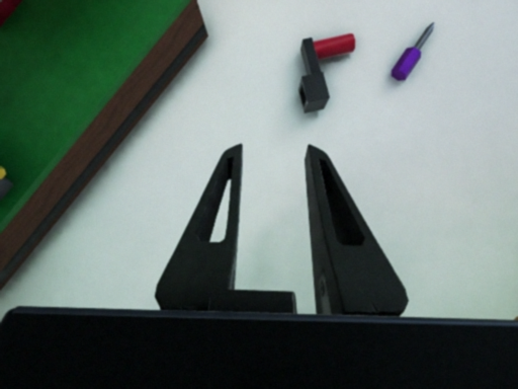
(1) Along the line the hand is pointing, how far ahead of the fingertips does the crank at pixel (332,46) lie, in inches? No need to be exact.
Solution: 5
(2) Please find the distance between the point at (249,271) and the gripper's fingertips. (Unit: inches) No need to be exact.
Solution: 5
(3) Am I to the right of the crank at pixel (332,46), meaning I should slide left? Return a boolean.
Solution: False
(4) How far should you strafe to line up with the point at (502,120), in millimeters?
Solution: right 173
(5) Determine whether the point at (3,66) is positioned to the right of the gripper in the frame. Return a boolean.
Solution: False
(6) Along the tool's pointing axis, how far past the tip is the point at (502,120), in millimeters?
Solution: 92
